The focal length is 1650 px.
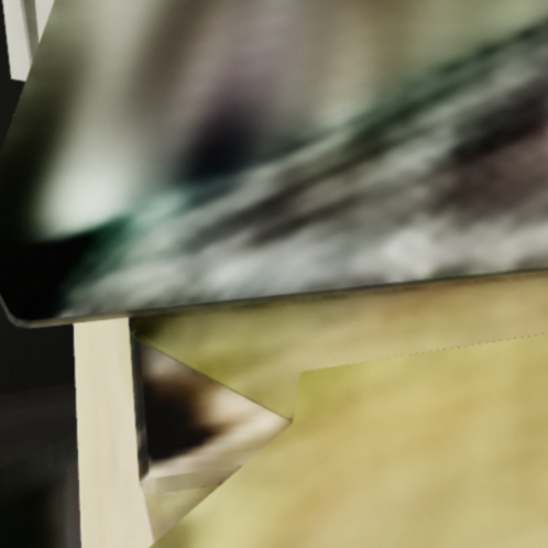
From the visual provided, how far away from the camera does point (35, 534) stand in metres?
1.90

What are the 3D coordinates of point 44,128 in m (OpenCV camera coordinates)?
(-0.068, -0.044, 0.495)

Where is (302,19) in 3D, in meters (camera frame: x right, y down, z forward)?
(0.009, -0.082, 0.528)

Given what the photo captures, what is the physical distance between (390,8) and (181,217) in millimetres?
116

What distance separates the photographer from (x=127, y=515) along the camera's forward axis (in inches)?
32.17

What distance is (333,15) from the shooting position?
1.732 feet

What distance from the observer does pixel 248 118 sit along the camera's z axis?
0.49 metres

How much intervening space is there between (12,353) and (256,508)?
5.391 feet

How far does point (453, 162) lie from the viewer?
0.47m

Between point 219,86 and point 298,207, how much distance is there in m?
0.06

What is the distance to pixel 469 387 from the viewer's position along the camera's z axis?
0.42 m

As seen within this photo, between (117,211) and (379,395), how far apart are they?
0.321 feet

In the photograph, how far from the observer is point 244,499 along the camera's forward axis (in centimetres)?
39.7

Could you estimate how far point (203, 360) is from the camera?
432 millimetres

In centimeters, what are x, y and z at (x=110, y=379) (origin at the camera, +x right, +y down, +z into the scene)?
(-8.6, 5.5, 88.3)

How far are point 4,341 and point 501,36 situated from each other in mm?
1537

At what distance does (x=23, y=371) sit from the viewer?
2031mm
